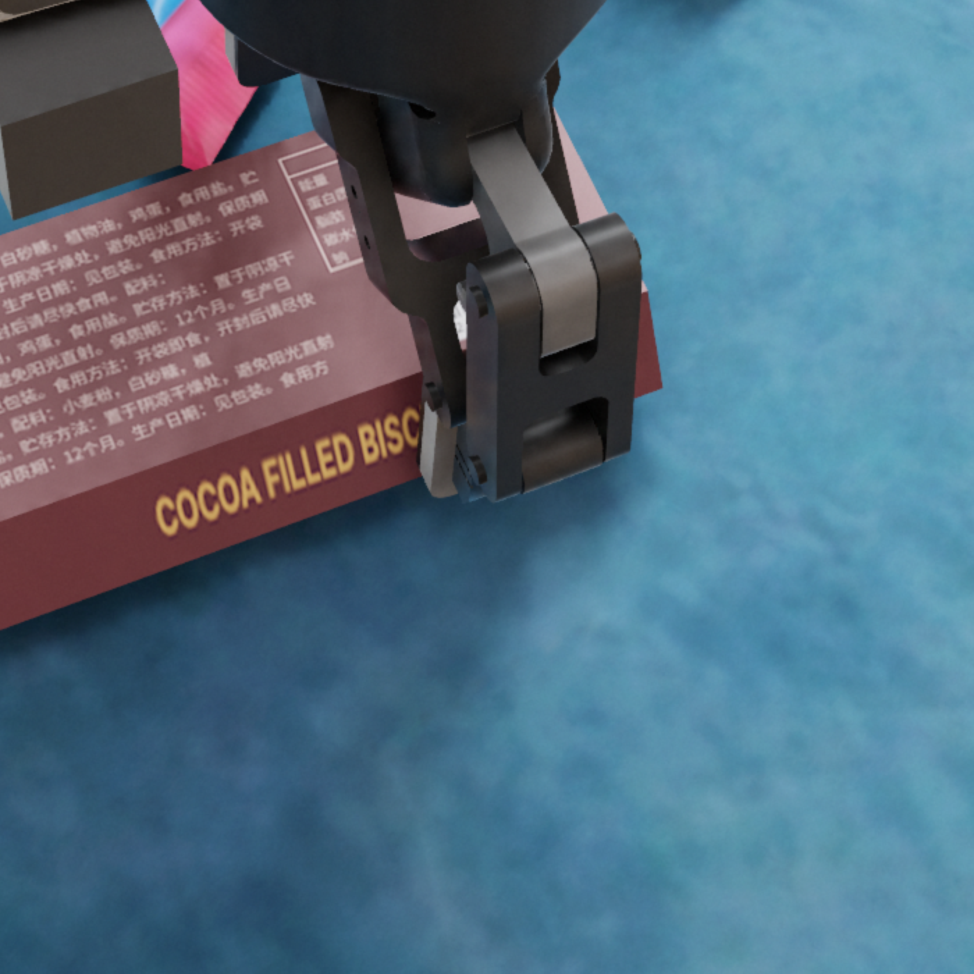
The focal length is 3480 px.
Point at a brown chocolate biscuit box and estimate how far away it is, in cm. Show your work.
Pixel: (10, 356)
Opposite edges: (90, 204), (216, 550)
Apparent span = sqrt((216 - 90)**2 + (550 - 204)**2) = 368 px
Real span ~ 6.6 cm
Depth = focal length * real span / apparent span = 3480 * 6.6 / 368 = 62.4 cm
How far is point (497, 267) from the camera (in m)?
0.523
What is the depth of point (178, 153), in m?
0.486
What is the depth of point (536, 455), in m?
0.563
